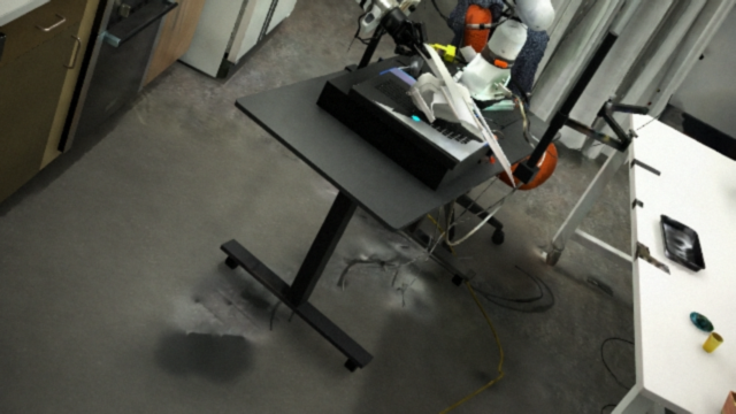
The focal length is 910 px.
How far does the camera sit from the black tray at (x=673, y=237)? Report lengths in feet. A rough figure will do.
Maybe 10 ft.
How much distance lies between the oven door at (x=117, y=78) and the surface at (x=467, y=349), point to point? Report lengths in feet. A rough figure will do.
Roughly 5 ft.
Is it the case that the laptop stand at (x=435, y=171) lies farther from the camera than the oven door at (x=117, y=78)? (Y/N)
N
